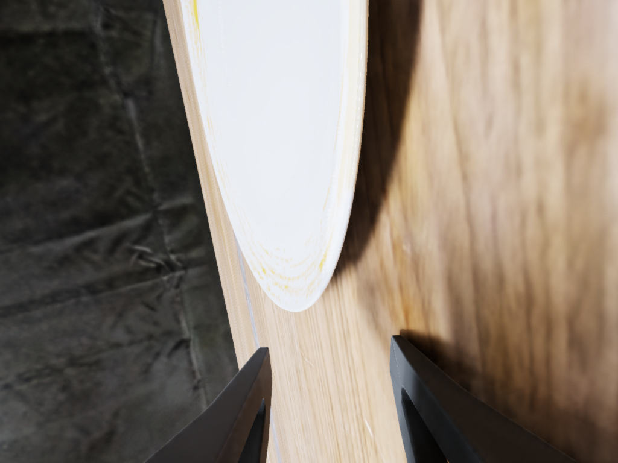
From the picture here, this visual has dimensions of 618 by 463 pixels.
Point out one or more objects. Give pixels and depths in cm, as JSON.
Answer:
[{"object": "white plate", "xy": [279, 138], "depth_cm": 16.3}]

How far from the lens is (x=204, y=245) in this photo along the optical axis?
0.612m

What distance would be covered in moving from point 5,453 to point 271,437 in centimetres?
43.9

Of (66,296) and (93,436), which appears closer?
(66,296)

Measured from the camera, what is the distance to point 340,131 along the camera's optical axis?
0.317ft

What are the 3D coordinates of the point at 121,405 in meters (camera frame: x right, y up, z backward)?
(-0.321, -0.297, -0.589)

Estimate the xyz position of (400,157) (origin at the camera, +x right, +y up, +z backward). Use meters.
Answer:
(0.024, 0.019, -0.089)

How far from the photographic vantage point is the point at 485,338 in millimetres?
76

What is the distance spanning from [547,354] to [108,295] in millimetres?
616

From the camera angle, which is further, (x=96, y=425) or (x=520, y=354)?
(x=96, y=425)

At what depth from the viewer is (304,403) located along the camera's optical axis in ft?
0.785

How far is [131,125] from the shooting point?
0.552 meters

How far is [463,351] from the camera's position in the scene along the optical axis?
8.3 cm

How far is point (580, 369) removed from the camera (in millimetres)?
58

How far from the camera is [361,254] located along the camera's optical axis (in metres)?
0.119

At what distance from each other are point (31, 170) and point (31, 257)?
12.8 cm

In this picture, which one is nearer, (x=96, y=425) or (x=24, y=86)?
(x=24, y=86)
